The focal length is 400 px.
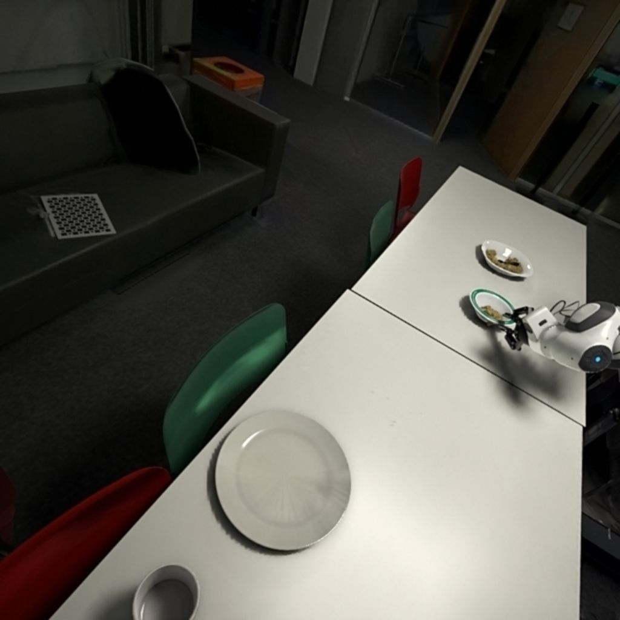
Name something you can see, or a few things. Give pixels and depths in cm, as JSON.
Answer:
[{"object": "green chair", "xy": [376, 235], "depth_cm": 166.5}, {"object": "red chair", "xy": [410, 187], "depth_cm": 219.3}, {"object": "white round plate", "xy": [301, 484], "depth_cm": 76.5}, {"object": "green-rimmed white bowl", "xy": [478, 301], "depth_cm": 133.2}]

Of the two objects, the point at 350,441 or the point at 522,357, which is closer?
the point at 350,441

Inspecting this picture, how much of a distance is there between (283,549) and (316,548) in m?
0.070

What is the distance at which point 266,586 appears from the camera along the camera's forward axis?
642 mm

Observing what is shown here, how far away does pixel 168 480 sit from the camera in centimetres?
74.7

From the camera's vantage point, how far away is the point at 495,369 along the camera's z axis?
1150 millimetres

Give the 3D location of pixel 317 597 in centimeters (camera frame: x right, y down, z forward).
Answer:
(1.2, 47.1, 65.0)

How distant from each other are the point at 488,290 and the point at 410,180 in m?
1.040

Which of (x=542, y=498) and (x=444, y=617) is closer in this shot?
(x=444, y=617)

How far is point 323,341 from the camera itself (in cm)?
105.3

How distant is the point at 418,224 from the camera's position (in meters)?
1.652

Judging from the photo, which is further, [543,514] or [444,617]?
[543,514]

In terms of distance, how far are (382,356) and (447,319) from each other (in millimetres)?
320

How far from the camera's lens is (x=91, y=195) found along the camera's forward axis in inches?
68.26

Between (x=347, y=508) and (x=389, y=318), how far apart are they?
0.581 meters

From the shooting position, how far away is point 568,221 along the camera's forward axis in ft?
6.943

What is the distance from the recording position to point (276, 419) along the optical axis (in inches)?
32.81

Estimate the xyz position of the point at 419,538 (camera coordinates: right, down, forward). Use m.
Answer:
(0.209, 0.436, 0.757)
